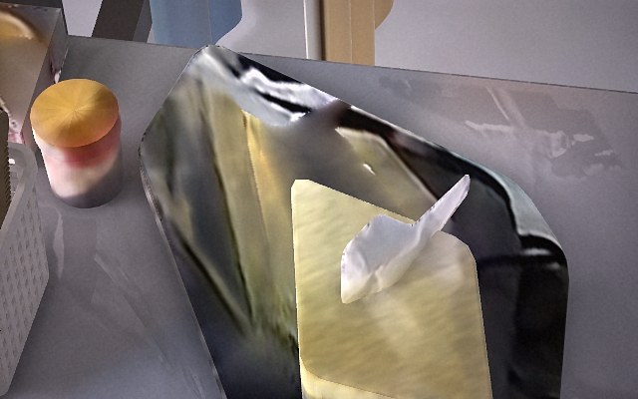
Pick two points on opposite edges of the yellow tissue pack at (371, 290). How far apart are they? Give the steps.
Real span ≈ 10.5 cm
Edge pixels: (296, 294), (478, 285)
Span in pixels = √((478 - 296)² + (294 - 285)²) = 182 px
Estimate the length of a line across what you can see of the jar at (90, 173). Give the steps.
Real span ≈ 4.9 cm
Edge pixels: (49, 182), (125, 167)
Span in pixels = √((125 - 49)² + (182 - 167)²) = 77 px
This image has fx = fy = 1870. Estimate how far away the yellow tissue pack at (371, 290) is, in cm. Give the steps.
Depth = focal length · real span / span in pixels = 1870 · 10.5 / 182 = 107.9 cm
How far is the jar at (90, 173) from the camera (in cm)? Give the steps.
Depth = focal length · real span / span in pixels = 1870 · 4.9 / 77 = 119.0 cm
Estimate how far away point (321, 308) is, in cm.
106.9
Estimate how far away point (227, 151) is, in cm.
120.4
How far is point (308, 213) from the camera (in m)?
1.110
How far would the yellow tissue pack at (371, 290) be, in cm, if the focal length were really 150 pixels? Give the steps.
Depth = focal length · real span / span in pixels = 150 · 10.5 / 182 = 8.7 cm
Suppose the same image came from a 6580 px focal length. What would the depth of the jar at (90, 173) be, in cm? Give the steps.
Depth = focal length · real span / span in pixels = 6580 · 4.9 / 77 = 418.7 cm
